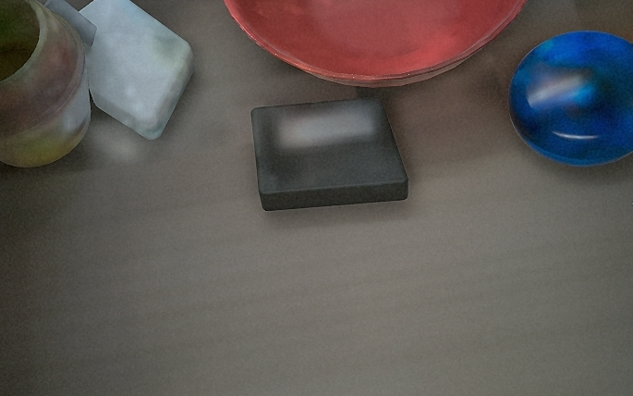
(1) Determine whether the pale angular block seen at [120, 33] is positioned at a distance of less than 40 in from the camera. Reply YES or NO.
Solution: YES
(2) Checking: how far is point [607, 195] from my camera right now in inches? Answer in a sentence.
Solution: That's 22.2 in.
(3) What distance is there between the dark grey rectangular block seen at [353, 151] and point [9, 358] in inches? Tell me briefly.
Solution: 7.4 in or so.
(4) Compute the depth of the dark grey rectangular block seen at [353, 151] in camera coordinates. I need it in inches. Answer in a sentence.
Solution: It's roughly 22.0 in from the lens.
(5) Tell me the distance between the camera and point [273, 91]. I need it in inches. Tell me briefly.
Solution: 23.7 in.
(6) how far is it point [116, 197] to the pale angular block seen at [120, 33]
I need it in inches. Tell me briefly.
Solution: Just about 3.2 in.
